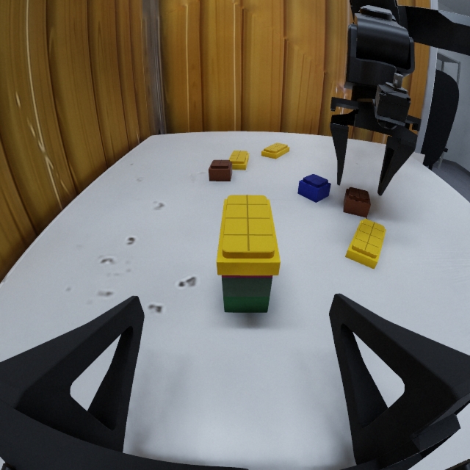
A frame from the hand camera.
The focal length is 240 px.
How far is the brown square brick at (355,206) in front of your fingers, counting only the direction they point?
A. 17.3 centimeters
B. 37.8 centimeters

A

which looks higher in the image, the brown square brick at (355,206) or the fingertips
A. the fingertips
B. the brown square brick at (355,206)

B

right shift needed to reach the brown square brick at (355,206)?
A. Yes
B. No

A

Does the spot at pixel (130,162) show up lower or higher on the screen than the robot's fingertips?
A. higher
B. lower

A

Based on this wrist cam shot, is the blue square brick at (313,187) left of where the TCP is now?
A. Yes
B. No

B

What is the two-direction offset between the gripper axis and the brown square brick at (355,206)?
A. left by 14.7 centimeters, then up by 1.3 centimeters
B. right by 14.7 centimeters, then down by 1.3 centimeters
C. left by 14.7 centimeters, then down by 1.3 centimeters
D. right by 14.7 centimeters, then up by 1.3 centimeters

B

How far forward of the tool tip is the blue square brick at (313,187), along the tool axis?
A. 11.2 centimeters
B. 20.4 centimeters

B

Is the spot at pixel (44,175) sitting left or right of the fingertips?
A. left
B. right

A

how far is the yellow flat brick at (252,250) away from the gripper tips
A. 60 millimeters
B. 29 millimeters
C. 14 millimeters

B

